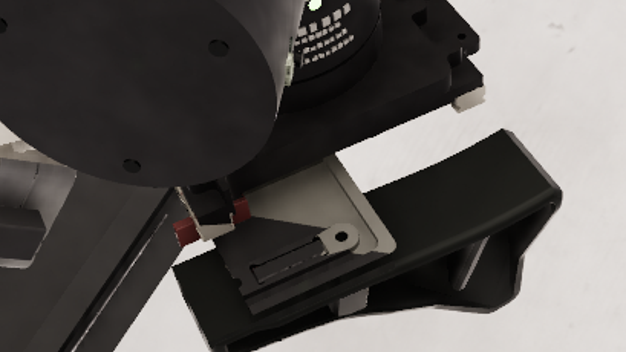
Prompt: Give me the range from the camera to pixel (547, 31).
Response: Approx. 64.7 cm.

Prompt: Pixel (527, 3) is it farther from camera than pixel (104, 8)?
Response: Yes.

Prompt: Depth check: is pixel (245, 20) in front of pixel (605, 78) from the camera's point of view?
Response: Yes.

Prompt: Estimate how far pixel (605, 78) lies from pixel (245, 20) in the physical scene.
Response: Approx. 48.6 cm.

